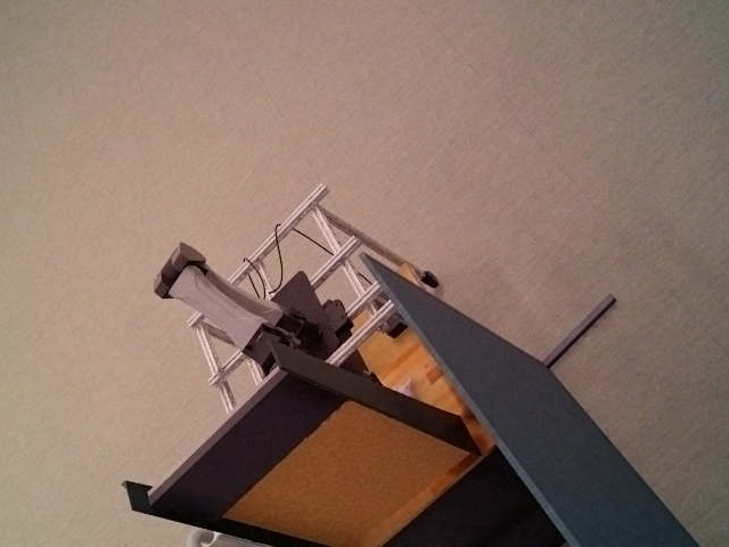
In this picture, how far from the camera is point column 452, row 536 in meters? 1.95 metres
In this picture, how far from the camera is point column 426, row 499 in meters? 1.80 metres
In this picture, how far from the camera is point column 426, row 185 in meters? 2.87 metres
In this picture, how far from the camera is point column 540, row 545 in meters? 2.13 metres
In this picture, how far from the camera is point column 436, row 466 in meters? 1.77 metres
In this picture, how far from the camera is point column 718, row 313 in meters? 2.16 metres
Camera-to-point column 375, row 13 range in meters? 3.34 metres
Measure how far point column 540, row 545 and point column 426, row 185 are from each other. I need it in meters. 1.15 metres
